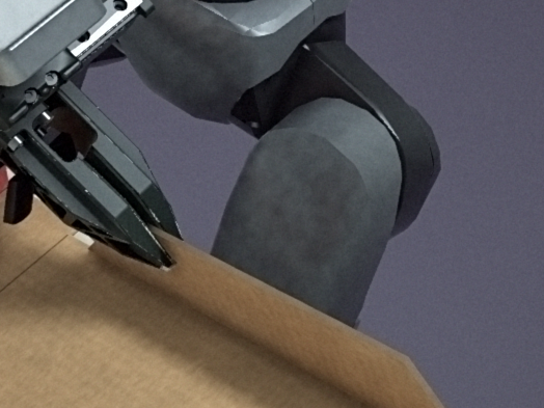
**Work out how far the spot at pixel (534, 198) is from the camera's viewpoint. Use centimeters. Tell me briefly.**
The depth of the spot at pixel (534, 198) is 148.5 centimeters.

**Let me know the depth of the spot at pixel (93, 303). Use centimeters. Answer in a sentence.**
As far as I can tell, the spot at pixel (93, 303) is 46.8 centimeters from the camera.

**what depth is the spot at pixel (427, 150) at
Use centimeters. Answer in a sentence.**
In this image, the depth of the spot at pixel (427, 150) is roughly 68.3 centimeters.

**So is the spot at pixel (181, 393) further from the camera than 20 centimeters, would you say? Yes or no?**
Yes

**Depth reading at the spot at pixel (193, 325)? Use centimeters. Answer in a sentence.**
Along the camera's viewing axis, the spot at pixel (193, 325) is 44.7 centimeters out.

